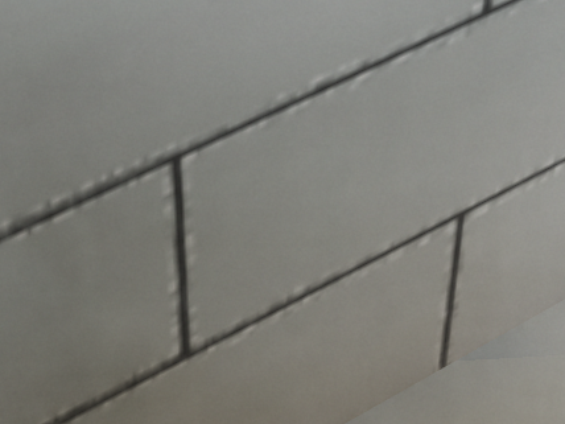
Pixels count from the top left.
- How far do you reckon the surface at [272, 239] is from the surface at [127, 241], in cm? Answer in JSON.
- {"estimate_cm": 2.6}
- Check: the surface at [379, 1] nearer than 12 cm to camera? Answer in JSON.
- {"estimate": false}
- Depth order question: does the surface at [127, 241] come after the surface at [359, 283] going away from the camera? Answer in JSON.
- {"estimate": false}
